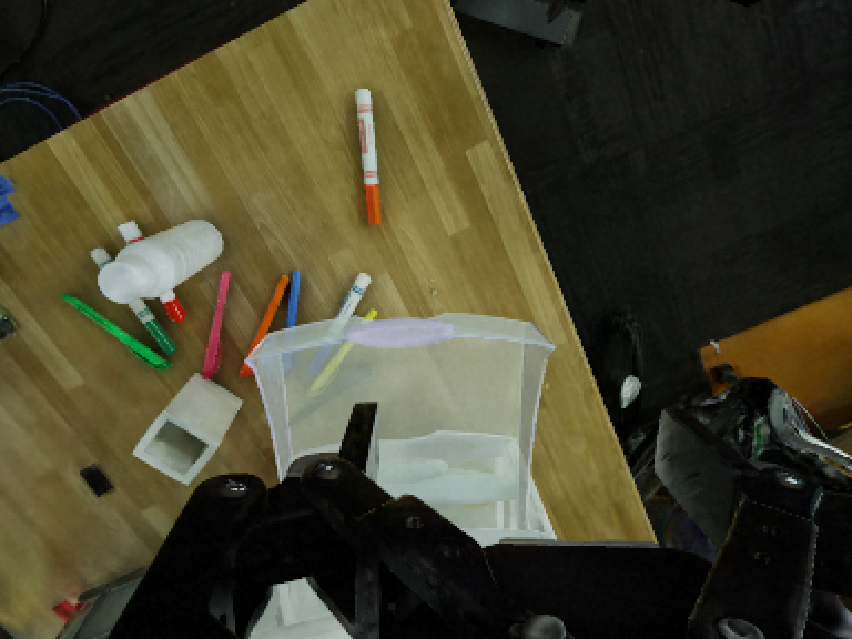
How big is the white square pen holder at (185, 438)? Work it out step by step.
Real size ~ 11.0 cm
Edges: (161, 470), (217, 386)
Apparent size = sqrt((217 - 161)**2 + (470 - 386)**2) = 101 px
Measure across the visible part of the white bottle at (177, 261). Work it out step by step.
Real size ~ 4.7 cm
Edges: (159, 233), (188, 277)
Apparent size = sqrt((188 - 159)**2 + (277 - 233)**2) = 53 px
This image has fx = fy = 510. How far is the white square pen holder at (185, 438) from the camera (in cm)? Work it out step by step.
Depth = focal length * real size / apparent size = 510 * 11.0 / 101 = 55.5 cm
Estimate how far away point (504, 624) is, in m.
0.068
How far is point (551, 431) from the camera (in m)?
0.671
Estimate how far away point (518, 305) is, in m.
0.610
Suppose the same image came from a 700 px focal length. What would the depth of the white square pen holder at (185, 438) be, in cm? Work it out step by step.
Depth = focal length * real size / apparent size = 700 * 11.0 / 101 = 76.2 cm
